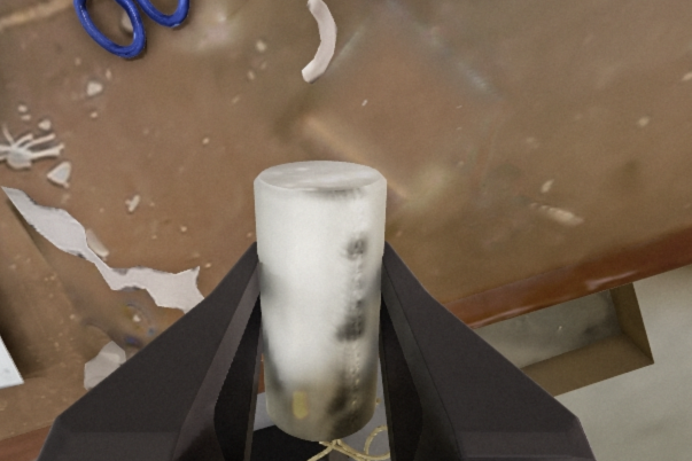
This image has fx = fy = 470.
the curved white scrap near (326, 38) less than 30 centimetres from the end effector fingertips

Yes.

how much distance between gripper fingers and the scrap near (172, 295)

15.4 centimetres.

